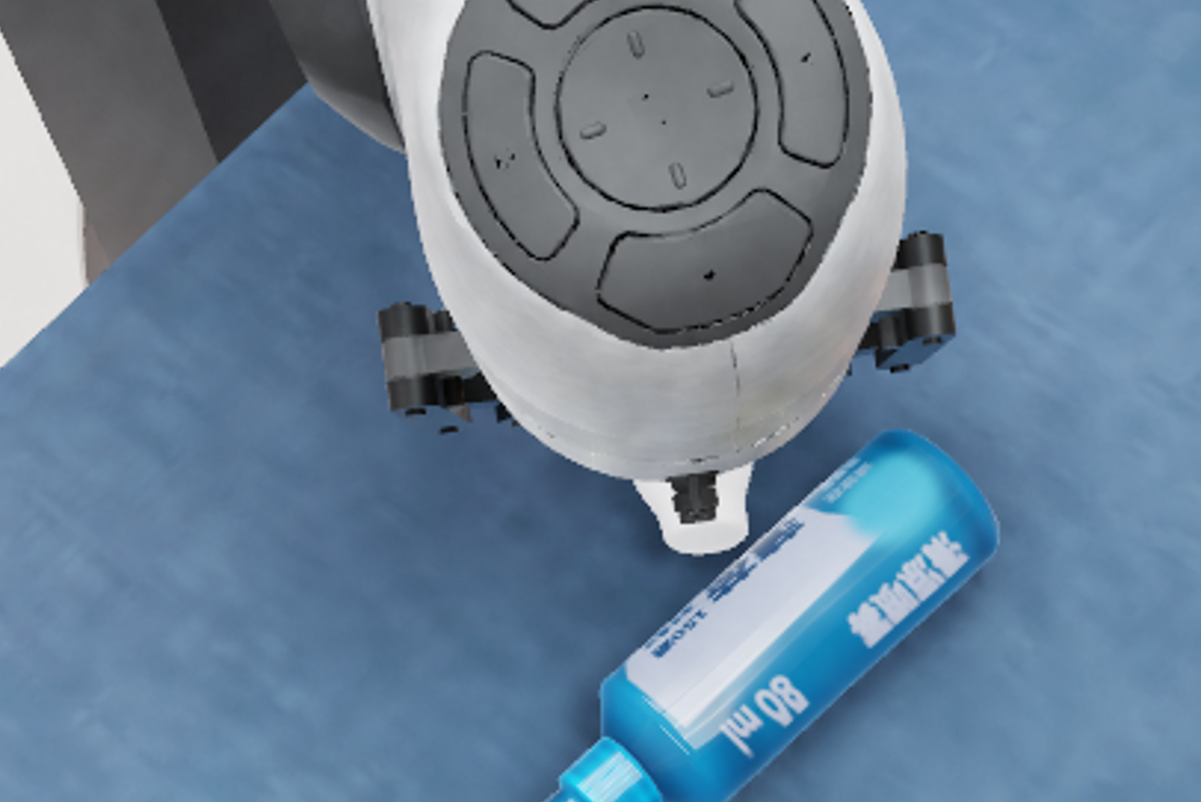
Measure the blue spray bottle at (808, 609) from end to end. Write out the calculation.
Actual span ≈ 11.2 cm
Opposite edges: (639, 765), (961, 470)
Span in the image = √((961 − 639)² + (765 − 470)²) = 437 px
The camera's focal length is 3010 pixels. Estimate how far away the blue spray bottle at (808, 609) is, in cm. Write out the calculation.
Distance from the camera = focal length × actual span / span in the image = 3010 × 11.2 / 437 = 77.1 cm
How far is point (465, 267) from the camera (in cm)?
48.9
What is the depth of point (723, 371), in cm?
49.7
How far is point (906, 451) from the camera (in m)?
0.78
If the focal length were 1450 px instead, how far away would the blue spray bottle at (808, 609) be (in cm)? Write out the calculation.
Distance from the camera = focal length × actual span / span in the image = 1450 × 11.2 / 437 = 37.2 cm
